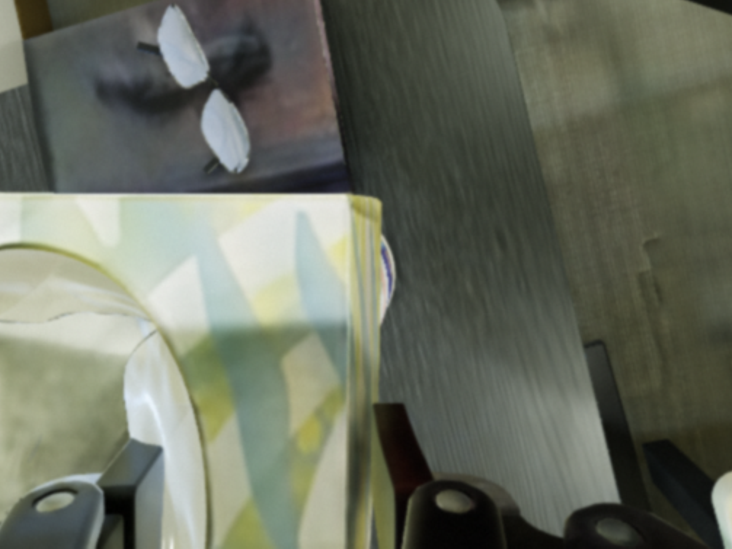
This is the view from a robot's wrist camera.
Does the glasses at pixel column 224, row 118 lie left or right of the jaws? left
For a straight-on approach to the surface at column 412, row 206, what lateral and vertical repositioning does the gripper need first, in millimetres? right by 80mm, up by 57mm
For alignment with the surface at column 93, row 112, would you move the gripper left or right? left
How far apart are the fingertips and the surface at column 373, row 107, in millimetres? around 336mm
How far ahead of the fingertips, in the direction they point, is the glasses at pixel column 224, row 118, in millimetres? around 251mm
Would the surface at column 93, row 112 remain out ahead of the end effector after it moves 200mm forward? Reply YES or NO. YES
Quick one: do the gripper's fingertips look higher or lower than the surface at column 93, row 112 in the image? lower
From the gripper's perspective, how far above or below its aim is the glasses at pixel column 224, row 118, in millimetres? up by 117mm
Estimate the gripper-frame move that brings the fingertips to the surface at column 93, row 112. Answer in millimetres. left by 169mm, up by 129mm, forward by 291mm
